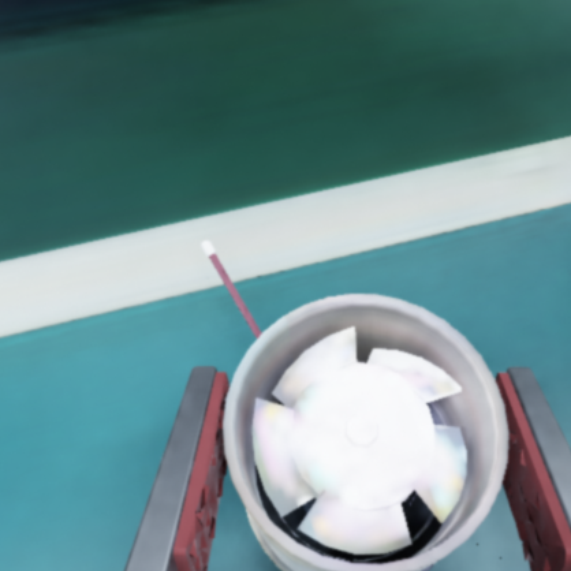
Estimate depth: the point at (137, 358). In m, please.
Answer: 0.191 meters
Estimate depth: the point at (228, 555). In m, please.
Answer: 0.156 meters
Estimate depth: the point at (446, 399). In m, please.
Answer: 0.126 meters
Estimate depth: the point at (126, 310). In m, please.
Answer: 0.202 meters
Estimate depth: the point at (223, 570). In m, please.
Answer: 0.154 meters
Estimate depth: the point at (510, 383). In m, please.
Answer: 0.103 meters
